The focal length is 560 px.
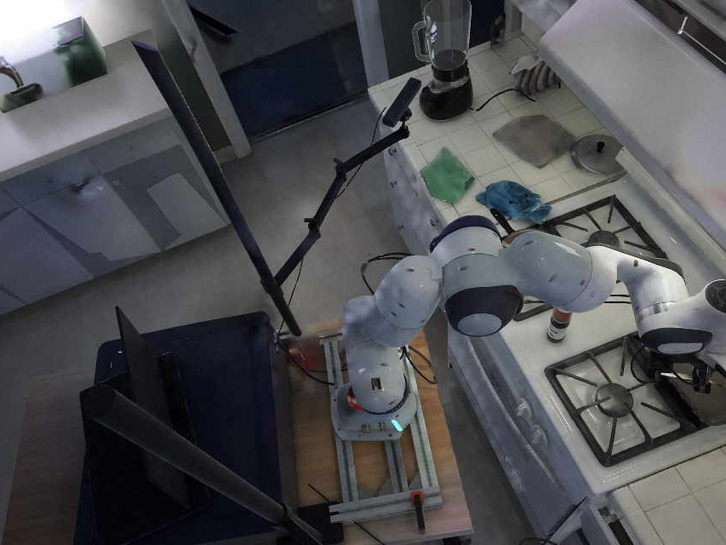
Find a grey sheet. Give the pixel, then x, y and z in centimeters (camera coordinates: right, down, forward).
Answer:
(537, 136), at (56.3, -43.9, 184.8)

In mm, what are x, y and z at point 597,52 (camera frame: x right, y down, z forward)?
(434, -407, 1063)

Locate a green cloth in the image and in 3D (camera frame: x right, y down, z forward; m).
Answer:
[454, 184], at (0.289, -0.278, 1.792)

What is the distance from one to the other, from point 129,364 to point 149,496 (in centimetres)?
32.4

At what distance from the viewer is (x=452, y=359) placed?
2.226 metres

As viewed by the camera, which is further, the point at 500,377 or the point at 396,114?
the point at 500,377

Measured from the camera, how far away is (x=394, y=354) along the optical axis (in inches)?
45.24

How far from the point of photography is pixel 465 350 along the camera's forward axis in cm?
192.6

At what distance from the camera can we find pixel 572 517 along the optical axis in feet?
4.832

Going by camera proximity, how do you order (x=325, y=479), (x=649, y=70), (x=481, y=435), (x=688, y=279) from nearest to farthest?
(x=649, y=70)
(x=325, y=479)
(x=688, y=279)
(x=481, y=435)

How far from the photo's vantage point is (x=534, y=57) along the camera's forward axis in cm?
183.4

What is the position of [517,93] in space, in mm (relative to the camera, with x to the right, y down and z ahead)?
(523, -607, 1934)

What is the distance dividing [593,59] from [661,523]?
95.9 centimetres

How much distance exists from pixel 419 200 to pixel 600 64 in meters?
1.049

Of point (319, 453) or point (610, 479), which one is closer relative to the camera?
point (610, 479)

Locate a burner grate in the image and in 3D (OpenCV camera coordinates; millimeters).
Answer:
[605,459], at (543, 419, 1289)

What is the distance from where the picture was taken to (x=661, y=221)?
162.7 centimetres

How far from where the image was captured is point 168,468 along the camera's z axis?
113.7cm

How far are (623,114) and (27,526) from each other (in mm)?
1721

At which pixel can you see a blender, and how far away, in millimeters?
[437, 106], 1918 millimeters

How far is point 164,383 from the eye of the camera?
1.377 m
